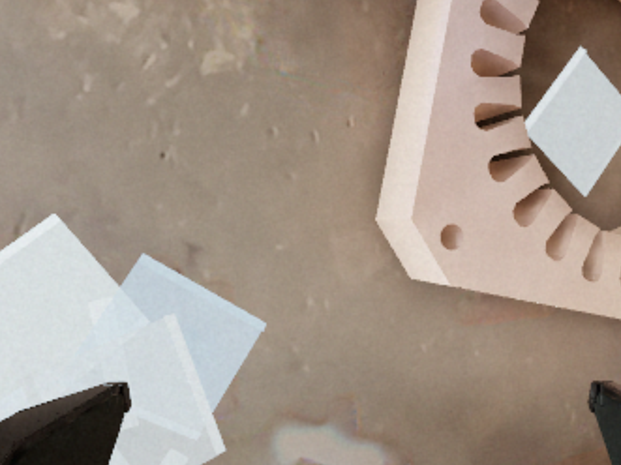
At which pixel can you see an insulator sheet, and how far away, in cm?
(603, 120), 17.8 cm

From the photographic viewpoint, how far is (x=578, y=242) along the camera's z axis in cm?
15.1

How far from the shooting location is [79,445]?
88mm

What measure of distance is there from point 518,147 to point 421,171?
0.097 ft

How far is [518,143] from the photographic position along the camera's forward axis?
145 mm

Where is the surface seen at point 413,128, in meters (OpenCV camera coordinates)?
(0.028, -0.028, 0.145)

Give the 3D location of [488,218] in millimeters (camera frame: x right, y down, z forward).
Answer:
(47, -4, 143)

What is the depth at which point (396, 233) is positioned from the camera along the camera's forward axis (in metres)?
0.150

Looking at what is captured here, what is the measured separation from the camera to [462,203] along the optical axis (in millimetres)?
140

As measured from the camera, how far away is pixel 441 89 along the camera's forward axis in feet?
0.454

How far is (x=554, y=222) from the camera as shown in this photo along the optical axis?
0.487 ft

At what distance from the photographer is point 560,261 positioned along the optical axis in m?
0.149

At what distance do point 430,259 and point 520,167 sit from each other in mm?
35
